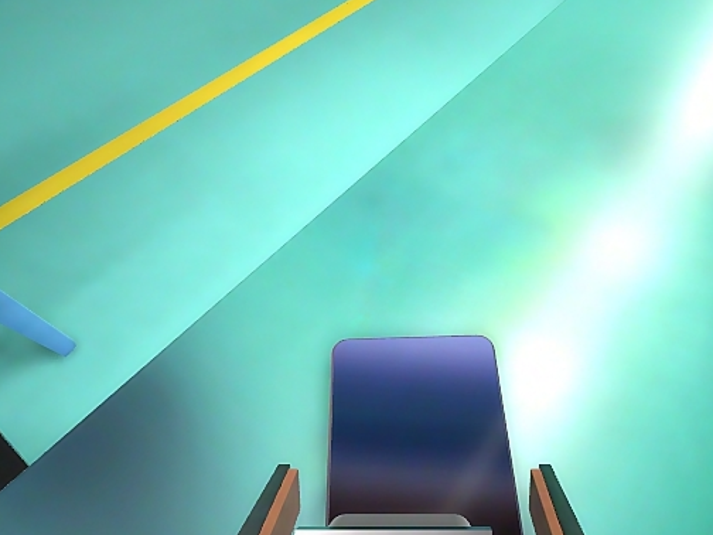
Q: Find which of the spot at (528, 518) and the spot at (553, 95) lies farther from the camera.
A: The spot at (553, 95)
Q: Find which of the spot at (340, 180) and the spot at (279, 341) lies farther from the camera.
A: The spot at (340, 180)
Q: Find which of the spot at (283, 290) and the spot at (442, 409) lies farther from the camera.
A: The spot at (283, 290)
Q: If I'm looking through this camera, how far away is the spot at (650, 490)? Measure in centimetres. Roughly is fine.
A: 23 centimeters
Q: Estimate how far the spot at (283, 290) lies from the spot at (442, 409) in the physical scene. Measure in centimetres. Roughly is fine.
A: 11 centimeters
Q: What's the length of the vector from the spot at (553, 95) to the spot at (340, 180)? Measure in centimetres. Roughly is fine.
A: 101 centimeters
